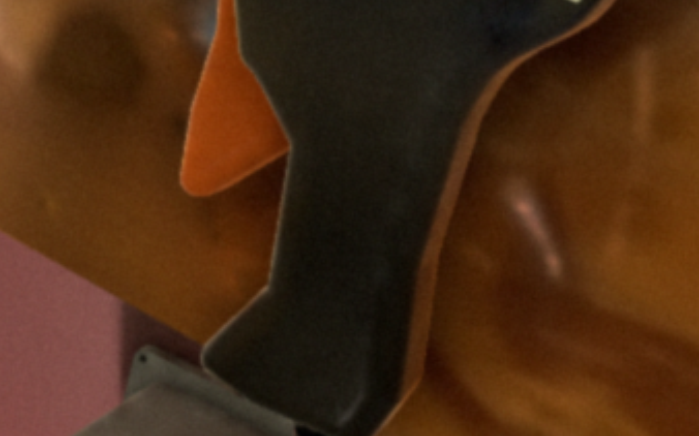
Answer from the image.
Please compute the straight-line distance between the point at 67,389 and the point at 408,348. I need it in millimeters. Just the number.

747

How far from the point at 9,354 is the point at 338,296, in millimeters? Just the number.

776

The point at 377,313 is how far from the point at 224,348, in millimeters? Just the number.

25

